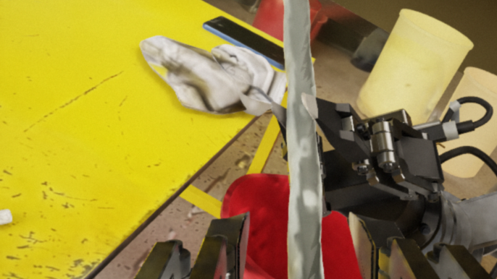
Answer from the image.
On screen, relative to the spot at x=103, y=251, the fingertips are higher.
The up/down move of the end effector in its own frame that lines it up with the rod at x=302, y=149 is 2.8 cm up.
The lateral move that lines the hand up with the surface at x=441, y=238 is 10.2 cm to the right.
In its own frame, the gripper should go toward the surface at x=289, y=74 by 0.4 cm to the left and 5.9 cm up.
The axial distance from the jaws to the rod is 0.6 cm.
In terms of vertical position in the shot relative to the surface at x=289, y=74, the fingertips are further down.
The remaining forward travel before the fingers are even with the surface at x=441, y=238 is 14.2 cm.
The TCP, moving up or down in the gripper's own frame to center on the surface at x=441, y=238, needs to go 5.9 cm down.
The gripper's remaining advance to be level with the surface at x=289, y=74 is 3.5 cm.
